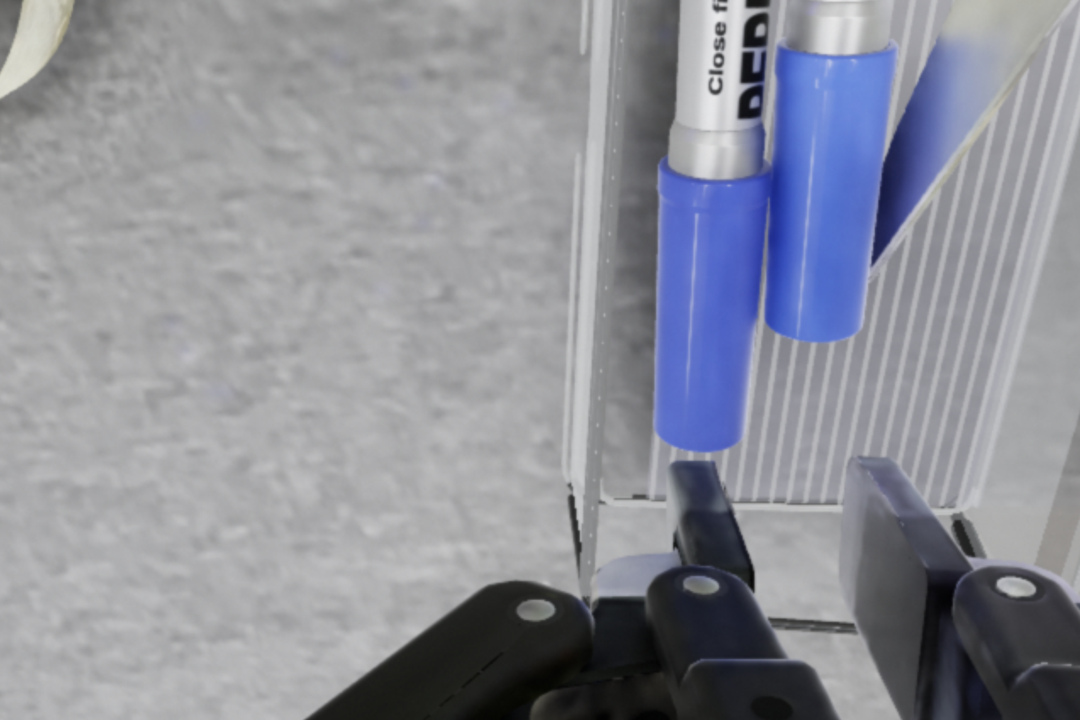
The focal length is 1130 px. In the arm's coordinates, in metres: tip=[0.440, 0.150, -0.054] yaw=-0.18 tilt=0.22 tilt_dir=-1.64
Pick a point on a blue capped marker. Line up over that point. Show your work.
Blue capped marker: pixel (709, 126)
Going straight down, the gripper lands at: (742, 397)
Gap right in the image ≈ -0.012 m
Gap up in the image ≈ 0.055 m
Image right, in the arm's axes = (cos(yaw), sin(yaw)) = (cos(-0.18), sin(-0.18)) = (0.984, -0.179)
Image up, in the arm's axes = (-sin(yaw), cos(yaw)) = (0.179, 0.984)
Move = gap right × image right + gap up × image up = -0.012 × (0.984, -0.179) + 0.055 × (0.179, 0.984) = (-0.002, 0.056) m
New position = tip + move = (0.440, 0.150) + (-0.002, 0.056) = (0.438, 0.206) m
Length of the move = √((-0.002)² + 0.056²) = 0.056 m
Lined up already (within 0.02 m)? 0.056 ≥ 0.02, so no
